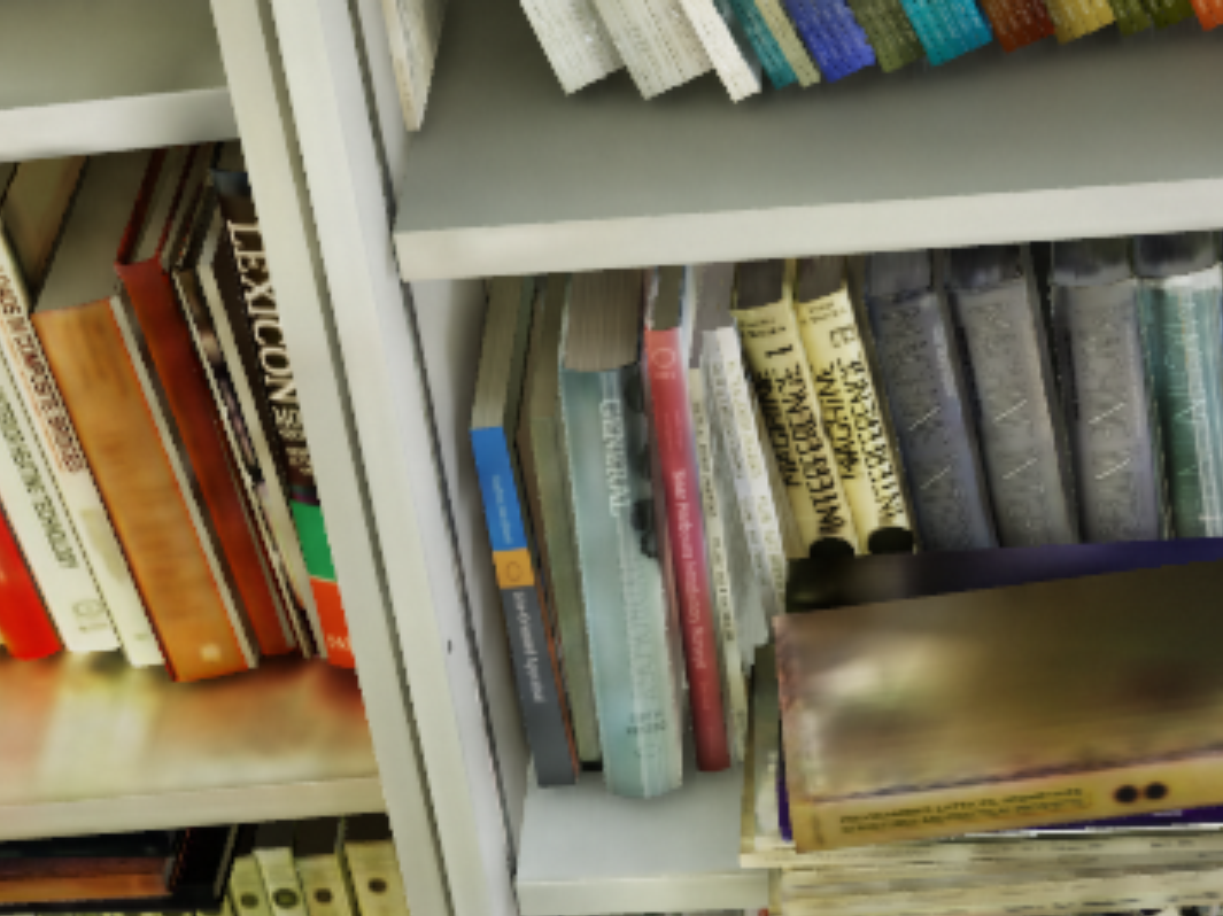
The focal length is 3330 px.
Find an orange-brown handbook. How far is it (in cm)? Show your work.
Location: (70, 297)
Edges: (79, 178), (186, 681)
Span in the image = sqrt((186 - 79)**2 + (681 - 178)**2) = 514 px
Physical span ~ 26.9 cm
Distance = focal length * physical span / span in the image = 3330 * 26.9 / 514 = 174.3 cm
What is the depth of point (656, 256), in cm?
148.3
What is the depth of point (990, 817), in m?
1.525
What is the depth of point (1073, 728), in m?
1.539
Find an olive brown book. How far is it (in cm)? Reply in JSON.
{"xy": [935, 697], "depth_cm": 157.7}
